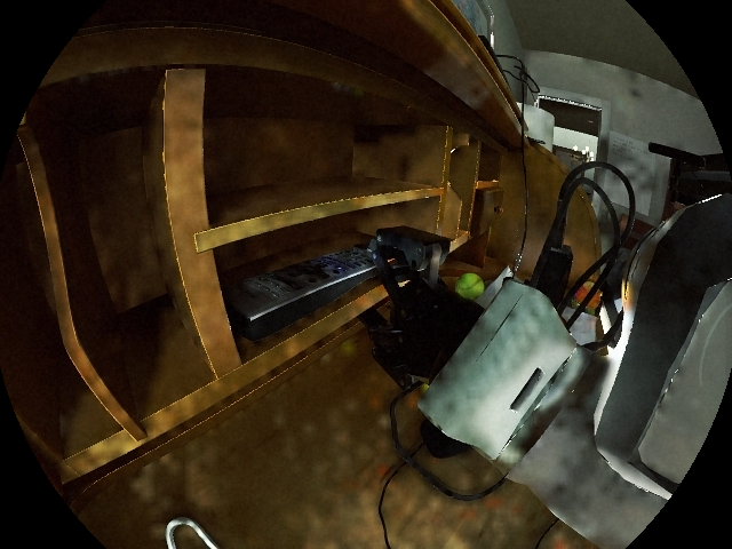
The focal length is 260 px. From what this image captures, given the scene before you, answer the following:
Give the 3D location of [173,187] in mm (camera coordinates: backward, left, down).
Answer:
(-82, 79, -36)

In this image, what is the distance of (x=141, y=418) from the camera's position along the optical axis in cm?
8.7

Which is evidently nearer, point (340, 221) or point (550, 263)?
point (550, 263)

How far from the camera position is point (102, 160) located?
0.116 metres

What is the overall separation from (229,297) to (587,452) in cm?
20.6

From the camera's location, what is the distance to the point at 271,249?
292 mm

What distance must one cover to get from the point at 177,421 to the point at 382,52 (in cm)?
29.0

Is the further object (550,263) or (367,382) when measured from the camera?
(367,382)

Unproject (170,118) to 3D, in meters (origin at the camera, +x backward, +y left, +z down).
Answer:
(-0.069, 0.077, -0.062)

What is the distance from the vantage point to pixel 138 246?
6.59 inches

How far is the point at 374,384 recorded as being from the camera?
32.4 cm

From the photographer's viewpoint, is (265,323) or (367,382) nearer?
(265,323)

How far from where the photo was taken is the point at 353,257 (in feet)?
0.814

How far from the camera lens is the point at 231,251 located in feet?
0.821

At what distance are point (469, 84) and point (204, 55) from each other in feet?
0.670

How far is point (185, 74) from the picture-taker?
0.065m

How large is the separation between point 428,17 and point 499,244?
2.296ft
